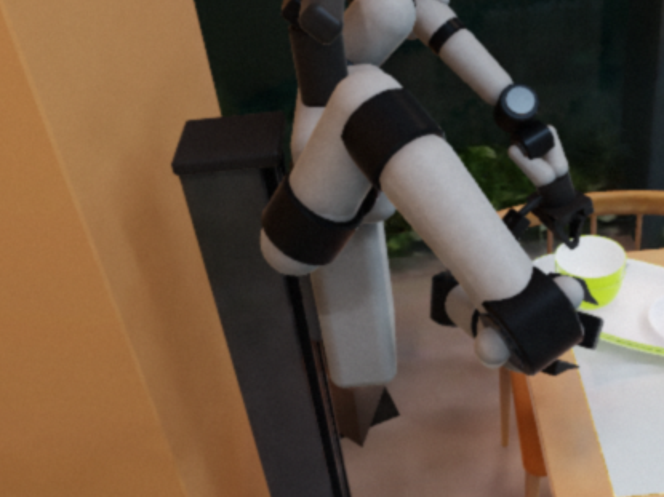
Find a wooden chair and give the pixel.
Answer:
[652, 198]

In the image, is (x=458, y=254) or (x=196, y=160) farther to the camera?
(x=196, y=160)

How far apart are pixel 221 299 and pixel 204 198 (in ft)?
0.519

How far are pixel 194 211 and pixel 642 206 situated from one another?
97.4 cm

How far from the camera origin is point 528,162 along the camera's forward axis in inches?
52.55

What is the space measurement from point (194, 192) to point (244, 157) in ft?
0.266

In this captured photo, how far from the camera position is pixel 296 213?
906mm

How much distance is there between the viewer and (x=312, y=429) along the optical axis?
51.29 inches

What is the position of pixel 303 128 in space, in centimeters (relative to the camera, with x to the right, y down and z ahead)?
(-3.2, -13.4, 97.8)

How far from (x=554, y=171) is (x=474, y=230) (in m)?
0.600

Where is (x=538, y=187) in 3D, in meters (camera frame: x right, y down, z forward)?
(0.326, -0.096, 1.353)

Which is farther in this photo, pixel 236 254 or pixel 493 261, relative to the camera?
pixel 236 254

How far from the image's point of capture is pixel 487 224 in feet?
2.591

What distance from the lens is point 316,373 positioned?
4.089 feet

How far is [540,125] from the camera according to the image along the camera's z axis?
4.374 ft

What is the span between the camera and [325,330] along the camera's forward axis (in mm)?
1146

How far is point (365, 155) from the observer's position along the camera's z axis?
833mm

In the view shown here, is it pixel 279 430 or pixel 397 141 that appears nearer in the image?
pixel 397 141
